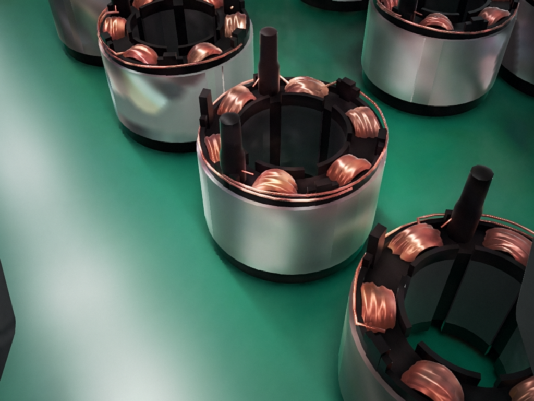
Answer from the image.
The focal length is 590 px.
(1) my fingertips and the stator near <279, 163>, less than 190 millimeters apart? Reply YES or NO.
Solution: YES.
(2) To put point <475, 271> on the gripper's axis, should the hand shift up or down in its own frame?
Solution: Down.
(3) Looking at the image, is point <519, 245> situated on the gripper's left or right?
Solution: Right.
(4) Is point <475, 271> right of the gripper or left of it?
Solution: Right.
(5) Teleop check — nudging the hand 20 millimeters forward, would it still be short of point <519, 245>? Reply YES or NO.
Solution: YES.
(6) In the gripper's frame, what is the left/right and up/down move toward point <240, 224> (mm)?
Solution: Left 6 millimeters, down 26 millimeters.
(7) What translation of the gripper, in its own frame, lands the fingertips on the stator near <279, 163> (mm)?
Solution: Right 4 millimeters, down 26 millimeters, forward 97 millimeters.
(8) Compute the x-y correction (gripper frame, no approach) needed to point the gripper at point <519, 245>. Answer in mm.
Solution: Right 53 millimeters, down 18 millimeters.
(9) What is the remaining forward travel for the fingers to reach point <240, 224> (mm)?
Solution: ~59 millimeters.
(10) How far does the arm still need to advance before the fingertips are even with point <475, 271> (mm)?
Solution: ~39 millimeters.
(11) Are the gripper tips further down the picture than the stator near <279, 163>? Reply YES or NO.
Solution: YES.
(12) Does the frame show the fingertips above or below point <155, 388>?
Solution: Above.
